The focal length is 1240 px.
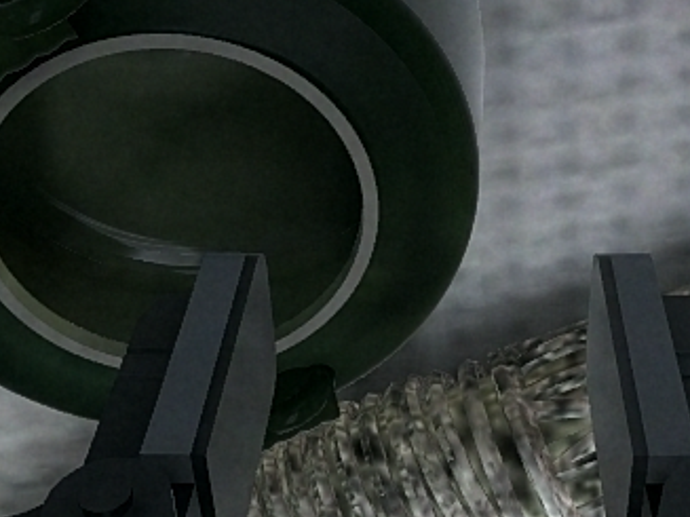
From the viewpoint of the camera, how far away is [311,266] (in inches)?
9.29

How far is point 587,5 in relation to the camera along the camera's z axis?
220 mm

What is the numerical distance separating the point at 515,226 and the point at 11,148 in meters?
0.096

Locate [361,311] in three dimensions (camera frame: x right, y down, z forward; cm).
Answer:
(0.3, 0.8, 18.7)

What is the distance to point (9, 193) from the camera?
8.97 inches

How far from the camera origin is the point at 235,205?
23.4 centimetres

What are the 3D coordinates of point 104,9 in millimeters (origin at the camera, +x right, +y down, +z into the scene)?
(-30, -31, 157)

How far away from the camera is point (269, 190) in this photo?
0.233 m

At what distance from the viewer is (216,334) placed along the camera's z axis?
0.141m

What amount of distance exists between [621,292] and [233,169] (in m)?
0.104

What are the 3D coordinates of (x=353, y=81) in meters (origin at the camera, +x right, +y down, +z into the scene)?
(0.001, -0.024, 0.165)

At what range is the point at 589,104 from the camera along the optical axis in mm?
232

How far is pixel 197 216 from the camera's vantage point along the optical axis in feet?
0.771

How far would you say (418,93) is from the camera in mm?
167

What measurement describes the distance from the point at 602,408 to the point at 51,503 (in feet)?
0.208

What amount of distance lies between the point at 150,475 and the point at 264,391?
37 mm
